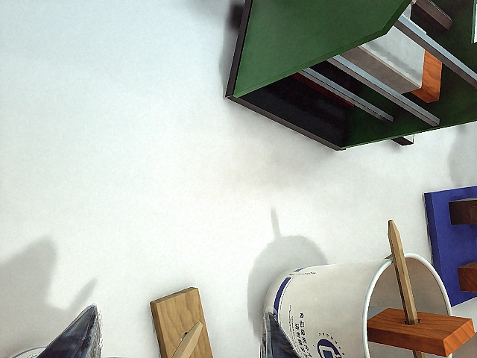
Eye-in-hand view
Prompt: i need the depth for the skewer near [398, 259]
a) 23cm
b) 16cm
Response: a)

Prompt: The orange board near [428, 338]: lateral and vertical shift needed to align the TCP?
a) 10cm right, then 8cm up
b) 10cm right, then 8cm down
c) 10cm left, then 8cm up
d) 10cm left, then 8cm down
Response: b)

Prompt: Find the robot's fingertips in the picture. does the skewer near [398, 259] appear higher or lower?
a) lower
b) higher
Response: b)

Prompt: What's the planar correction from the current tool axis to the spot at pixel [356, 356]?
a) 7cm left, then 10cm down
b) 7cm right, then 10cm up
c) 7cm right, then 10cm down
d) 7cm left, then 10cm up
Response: c)

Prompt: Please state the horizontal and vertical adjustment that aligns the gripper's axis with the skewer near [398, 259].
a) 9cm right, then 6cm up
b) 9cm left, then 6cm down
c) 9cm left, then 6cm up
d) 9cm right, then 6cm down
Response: d)

